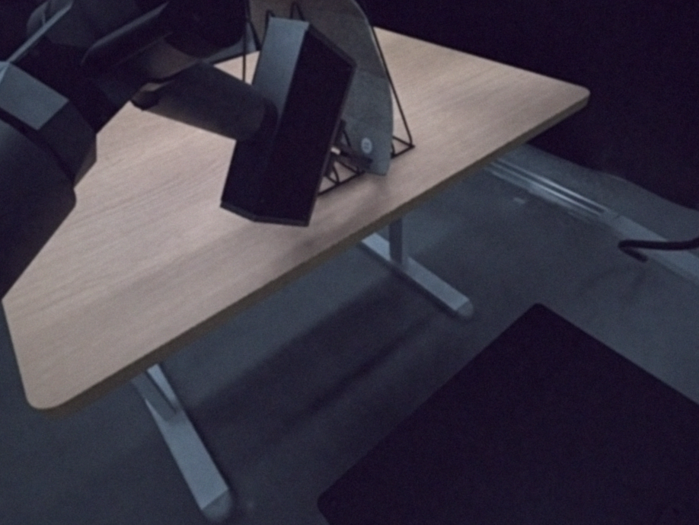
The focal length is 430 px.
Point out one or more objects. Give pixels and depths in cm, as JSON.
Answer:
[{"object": "black wire rack", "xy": [365, 8], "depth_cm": 50.1}]

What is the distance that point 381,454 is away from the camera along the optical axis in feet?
1.978

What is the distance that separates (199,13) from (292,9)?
0.337 meters

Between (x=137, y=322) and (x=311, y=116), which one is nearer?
(x=311, y=116)

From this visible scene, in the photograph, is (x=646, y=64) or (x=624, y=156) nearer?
(x=646, y=64)

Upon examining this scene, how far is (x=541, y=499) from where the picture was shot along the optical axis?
54.5 centimetres

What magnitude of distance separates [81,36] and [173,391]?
3.286ft

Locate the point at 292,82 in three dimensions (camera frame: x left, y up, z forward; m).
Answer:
(0.044, 0.140, 0.331)

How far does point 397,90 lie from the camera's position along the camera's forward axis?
0.705 m

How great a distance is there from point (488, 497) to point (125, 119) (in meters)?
0.780

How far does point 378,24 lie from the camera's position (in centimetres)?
179.3

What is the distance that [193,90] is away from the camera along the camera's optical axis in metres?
0.265

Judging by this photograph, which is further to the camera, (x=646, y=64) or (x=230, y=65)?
(x=646, y=64)

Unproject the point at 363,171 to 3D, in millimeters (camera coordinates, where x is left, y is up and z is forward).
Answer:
(-18, 114, 531)

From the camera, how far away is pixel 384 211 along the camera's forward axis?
47.6 centimetres

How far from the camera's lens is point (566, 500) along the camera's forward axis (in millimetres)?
541

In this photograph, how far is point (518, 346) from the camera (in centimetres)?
70.6

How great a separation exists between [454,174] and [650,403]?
45.3cm
